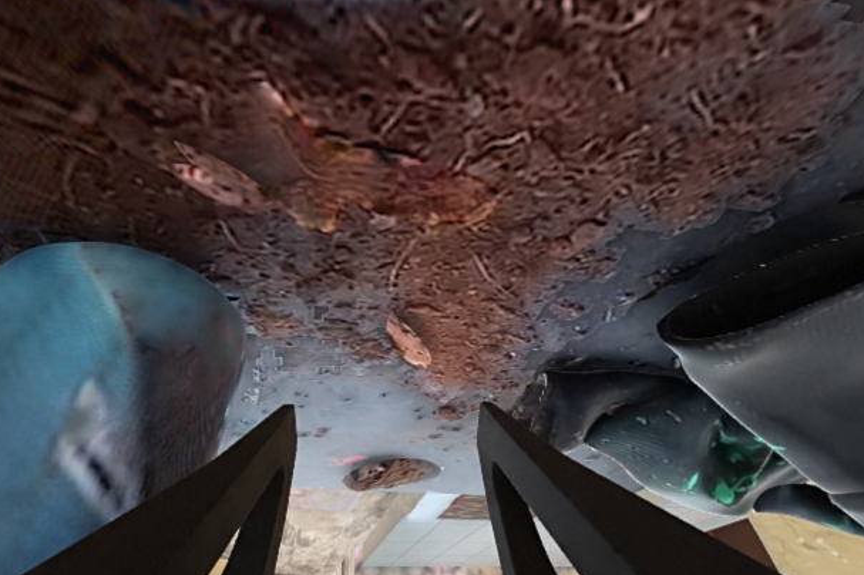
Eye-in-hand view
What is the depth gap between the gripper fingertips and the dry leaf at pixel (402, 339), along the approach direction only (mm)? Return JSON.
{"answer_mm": 62}
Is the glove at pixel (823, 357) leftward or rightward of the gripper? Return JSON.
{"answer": "right"}
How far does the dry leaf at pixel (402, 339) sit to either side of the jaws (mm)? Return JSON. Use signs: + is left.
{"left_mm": -7}
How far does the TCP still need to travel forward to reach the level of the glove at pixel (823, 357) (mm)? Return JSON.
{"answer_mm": 29}
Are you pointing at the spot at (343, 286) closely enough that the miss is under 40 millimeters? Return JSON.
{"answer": true}
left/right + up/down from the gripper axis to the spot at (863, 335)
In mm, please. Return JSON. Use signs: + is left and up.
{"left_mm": -158, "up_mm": 10}
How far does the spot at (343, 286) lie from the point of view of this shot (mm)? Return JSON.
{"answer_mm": 152}
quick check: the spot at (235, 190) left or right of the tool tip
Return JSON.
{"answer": "left"}
